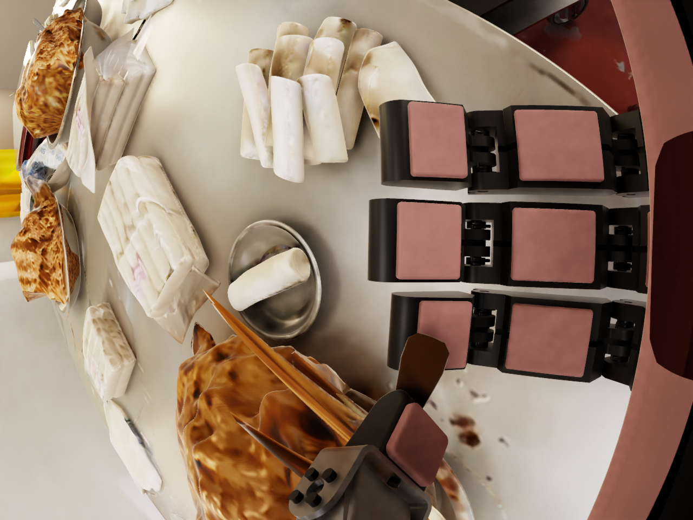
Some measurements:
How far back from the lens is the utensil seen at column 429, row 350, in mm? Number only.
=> 100
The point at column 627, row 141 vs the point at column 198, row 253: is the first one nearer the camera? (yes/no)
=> Yes
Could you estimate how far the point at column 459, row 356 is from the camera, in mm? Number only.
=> 112
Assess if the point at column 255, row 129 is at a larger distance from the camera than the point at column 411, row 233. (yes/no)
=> Yes
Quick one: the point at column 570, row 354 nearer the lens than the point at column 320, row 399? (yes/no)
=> Yes
